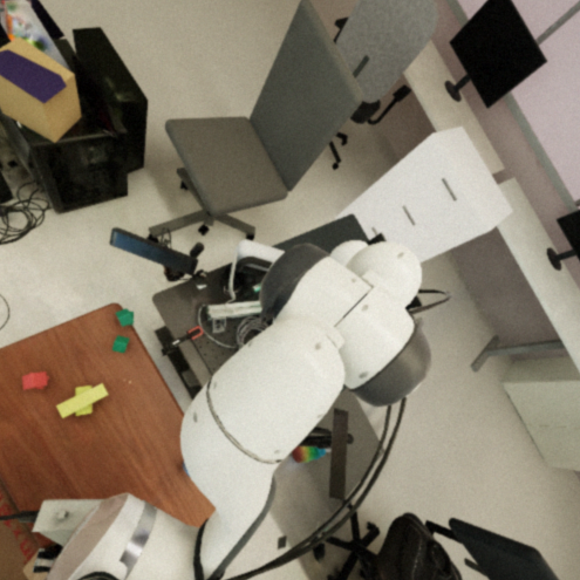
Estimate the camera's range to the surface at (389, 383). Reply in plain English. As far as I can tell, the surface at (389, 383) is 27.8 centimetres from the camera.
What is the distance between the camera and the surface at (106, 381)? Reply in plain English. The estimated depth of the surface at (106, 381) from the camera is 60.4 centimetres.
Seen from the camera, which is farther off, the tan box at (18, 94) or the chair at (308, 120)? Reply in plain English. Ranking the tan box at (18, 94) and the chair at (308, 120) by depth, the farther comes out as the chair.
